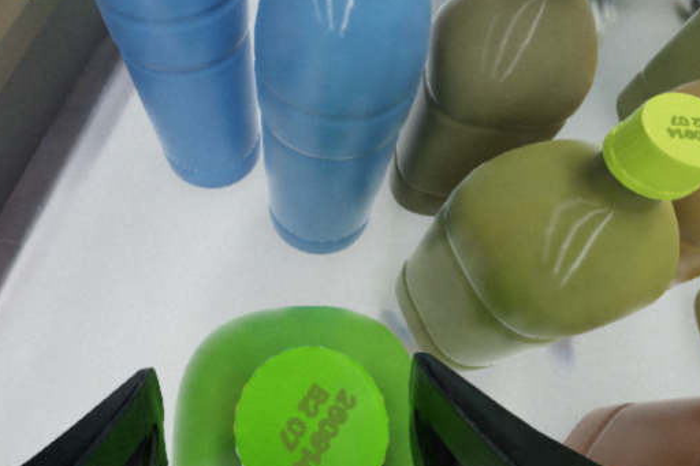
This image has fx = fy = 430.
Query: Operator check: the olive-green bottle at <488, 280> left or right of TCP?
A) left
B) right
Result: B
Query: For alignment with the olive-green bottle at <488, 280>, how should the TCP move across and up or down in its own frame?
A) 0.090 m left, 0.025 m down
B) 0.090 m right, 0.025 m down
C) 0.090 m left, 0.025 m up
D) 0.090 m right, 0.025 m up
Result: B
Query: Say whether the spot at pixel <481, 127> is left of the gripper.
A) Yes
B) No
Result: B
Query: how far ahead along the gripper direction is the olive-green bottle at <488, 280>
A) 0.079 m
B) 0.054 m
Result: A
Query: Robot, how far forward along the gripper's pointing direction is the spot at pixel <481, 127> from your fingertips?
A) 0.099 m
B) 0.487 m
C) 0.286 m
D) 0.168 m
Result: D
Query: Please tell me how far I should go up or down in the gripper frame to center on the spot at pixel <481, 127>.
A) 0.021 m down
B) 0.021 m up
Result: B
